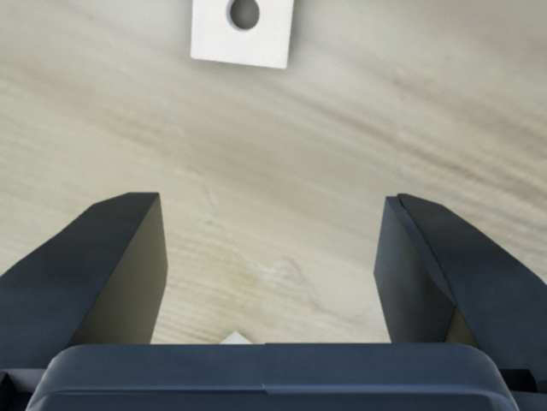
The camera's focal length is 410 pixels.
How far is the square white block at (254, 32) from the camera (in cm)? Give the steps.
Actual size ≈ 3.0 cm
Endpoints: (191, 30), (289, 34)
Size in the image = √((289 − 191)² + (34 − 30)²) = 98 px
Distance from the camera = focal length × actual size / size in the image = 410 × 3.0 / 98 = 12.6 cm
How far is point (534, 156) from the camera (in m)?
0.160
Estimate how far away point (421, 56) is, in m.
0.144
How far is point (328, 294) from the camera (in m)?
0.186
